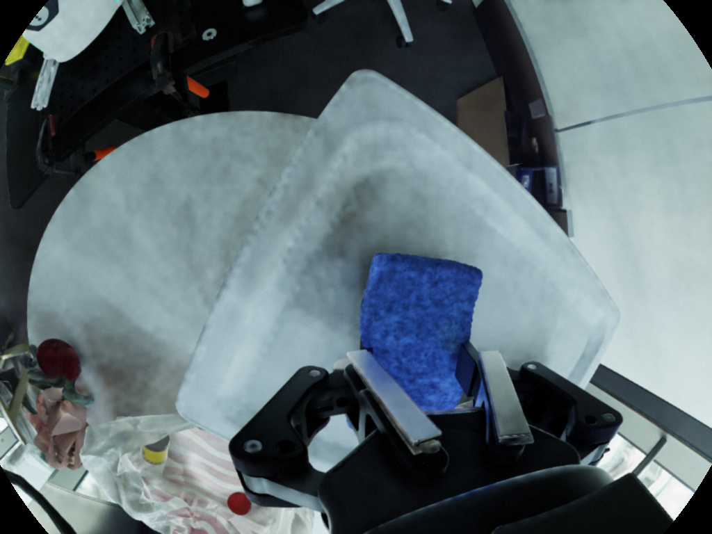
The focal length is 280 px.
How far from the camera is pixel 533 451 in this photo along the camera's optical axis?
0.061 metres

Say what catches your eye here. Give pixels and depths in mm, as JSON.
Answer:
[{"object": "red green artificial plant", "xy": [60, 372], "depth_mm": 228}]

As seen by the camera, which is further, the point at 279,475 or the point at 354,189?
the point at 354,189

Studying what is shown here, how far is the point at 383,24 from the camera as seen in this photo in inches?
35.73

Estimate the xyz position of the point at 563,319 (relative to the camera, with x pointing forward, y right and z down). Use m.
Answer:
(0.197, 0.182, 0.046)

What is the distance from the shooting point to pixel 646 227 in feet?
1.854

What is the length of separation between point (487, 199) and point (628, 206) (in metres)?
0.984

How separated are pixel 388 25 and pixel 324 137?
127.0 centimetres

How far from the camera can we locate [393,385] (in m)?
0.090

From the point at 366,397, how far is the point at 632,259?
1.125 meters

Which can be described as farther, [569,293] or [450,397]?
[569,293]

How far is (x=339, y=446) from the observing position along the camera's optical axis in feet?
0.597

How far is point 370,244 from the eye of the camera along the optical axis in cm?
16.0

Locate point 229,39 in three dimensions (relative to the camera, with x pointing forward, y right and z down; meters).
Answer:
(0.247, -0.161, -0.288)

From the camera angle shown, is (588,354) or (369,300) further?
(588,354)

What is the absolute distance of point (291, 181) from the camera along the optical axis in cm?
14.2

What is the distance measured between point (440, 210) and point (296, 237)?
87 millimetres

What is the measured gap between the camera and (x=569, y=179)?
875 millimetres
